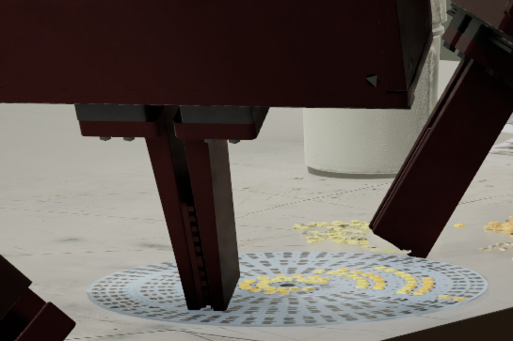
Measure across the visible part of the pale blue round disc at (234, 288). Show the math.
Actual span: about 14.0 cm
Endpoints: (86, 288), (488, 288)
Span in pixels = 488 - 86 = 402 px
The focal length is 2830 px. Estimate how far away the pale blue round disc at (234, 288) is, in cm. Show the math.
Distance from the camera = focal length * actual span / span in pixels = 2830 * 14.0 / 402 = 98.6 cm
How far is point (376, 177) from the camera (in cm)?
125.1
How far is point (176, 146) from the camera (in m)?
0.917
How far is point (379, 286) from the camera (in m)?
0.982
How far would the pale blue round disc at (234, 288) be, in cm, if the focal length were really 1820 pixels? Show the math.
Distance from the camera = focal length * actual span / span in pixels = 1820 * 14.0 / 402 = 63.4 cm
